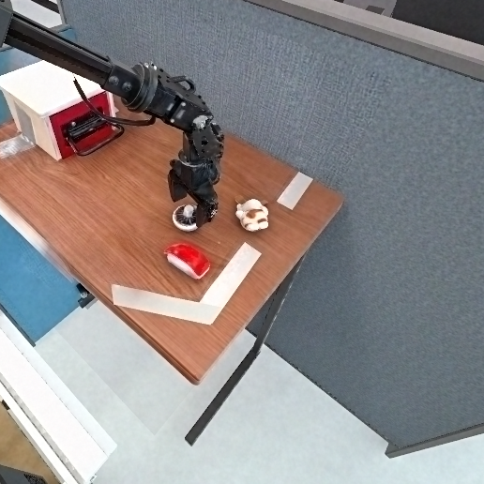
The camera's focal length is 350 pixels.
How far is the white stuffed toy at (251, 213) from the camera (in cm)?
52.0
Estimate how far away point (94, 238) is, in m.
0.518
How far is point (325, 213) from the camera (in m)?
0.576
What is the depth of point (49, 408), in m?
0.348
